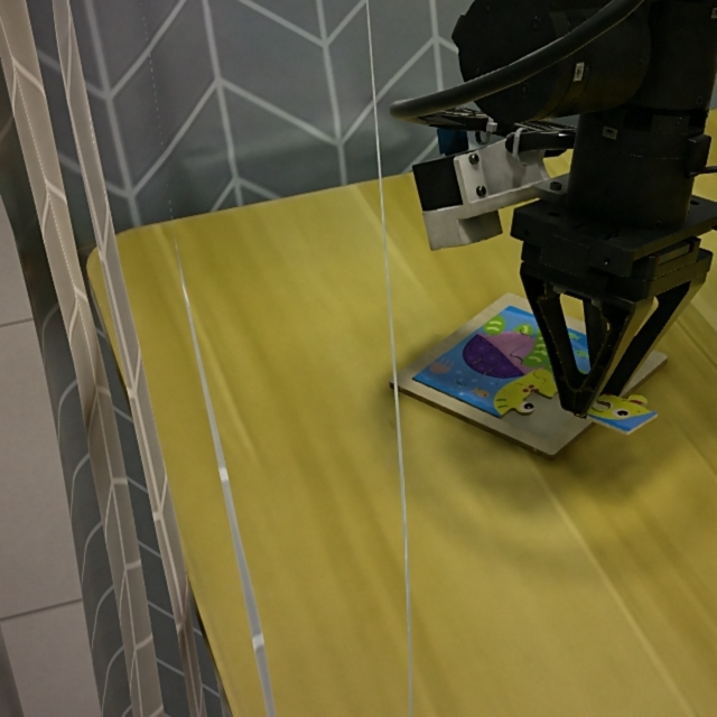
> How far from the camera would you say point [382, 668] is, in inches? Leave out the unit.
28.8
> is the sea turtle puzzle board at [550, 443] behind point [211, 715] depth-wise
No.
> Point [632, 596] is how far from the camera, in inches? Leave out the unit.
29.8
